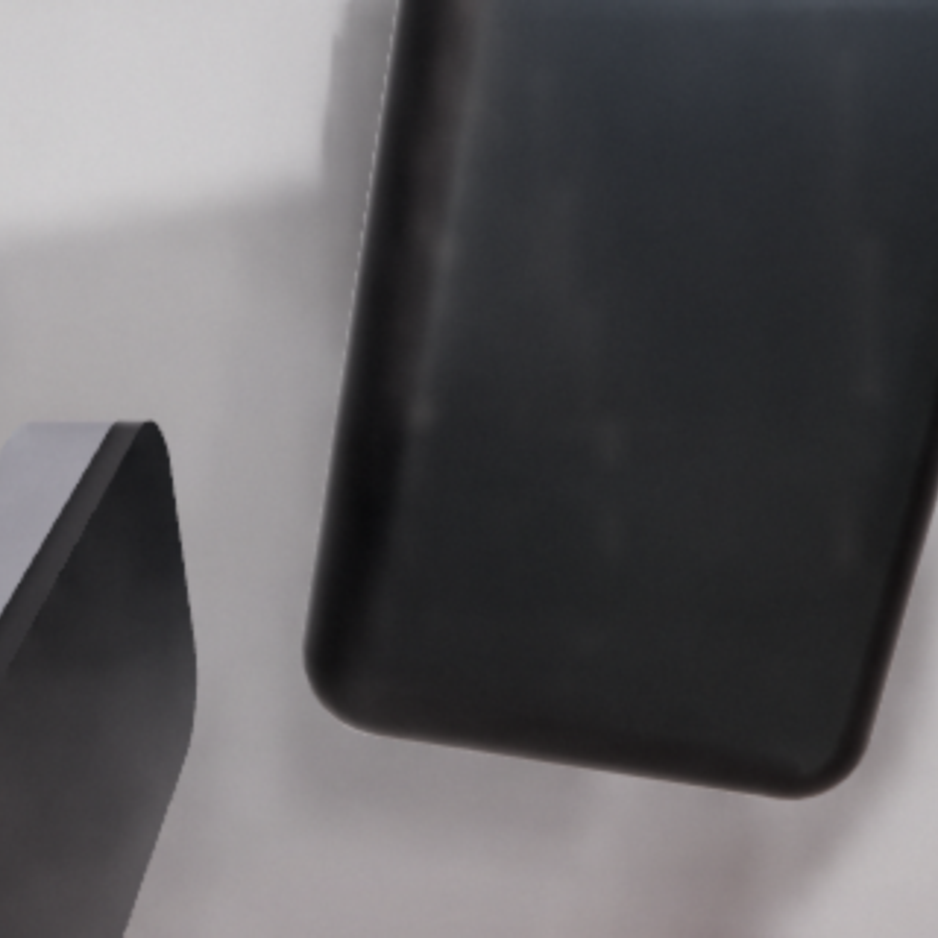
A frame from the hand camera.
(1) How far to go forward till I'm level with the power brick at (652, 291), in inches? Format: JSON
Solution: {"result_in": 0.4}
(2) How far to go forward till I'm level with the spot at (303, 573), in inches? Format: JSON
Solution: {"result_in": 3.5}
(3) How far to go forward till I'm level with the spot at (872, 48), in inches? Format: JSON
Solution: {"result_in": 0.5}
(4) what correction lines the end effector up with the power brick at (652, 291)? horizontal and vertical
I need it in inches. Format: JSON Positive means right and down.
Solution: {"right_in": 0.0, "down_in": -0.5}
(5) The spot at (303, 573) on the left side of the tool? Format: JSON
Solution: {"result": true}
